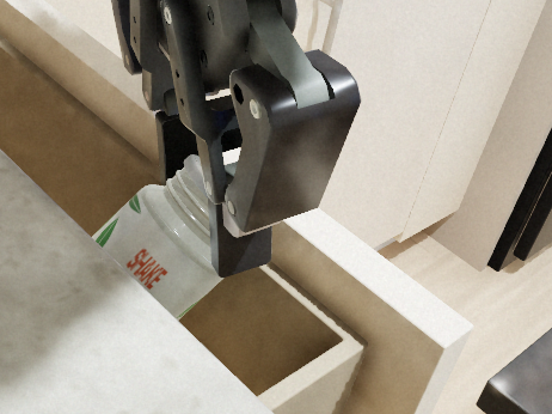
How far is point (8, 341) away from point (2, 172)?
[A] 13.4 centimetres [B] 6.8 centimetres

[B]

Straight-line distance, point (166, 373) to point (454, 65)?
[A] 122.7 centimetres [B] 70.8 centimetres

[A]

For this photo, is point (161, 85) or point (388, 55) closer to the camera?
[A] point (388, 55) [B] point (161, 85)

[B]

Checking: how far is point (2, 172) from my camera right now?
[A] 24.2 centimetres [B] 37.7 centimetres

[A]

